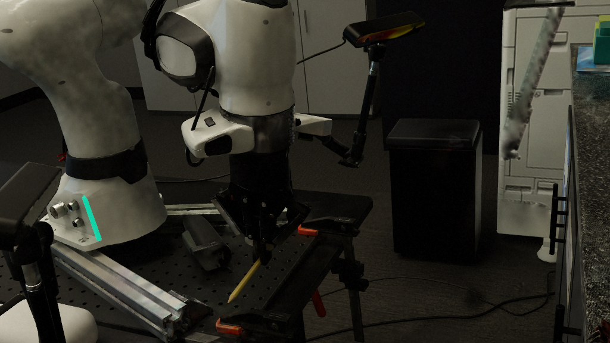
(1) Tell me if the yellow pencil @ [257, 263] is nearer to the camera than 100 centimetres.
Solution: yep
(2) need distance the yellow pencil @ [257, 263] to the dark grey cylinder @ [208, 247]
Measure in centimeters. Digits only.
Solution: 14.0
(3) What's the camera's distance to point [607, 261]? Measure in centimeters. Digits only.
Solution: 67.6
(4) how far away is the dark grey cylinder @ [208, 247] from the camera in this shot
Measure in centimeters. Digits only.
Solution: 89.4
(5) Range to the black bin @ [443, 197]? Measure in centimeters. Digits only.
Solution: 215.2
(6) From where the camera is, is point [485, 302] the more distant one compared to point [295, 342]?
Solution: yep
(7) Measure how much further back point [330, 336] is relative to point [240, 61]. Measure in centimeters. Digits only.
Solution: 132.2
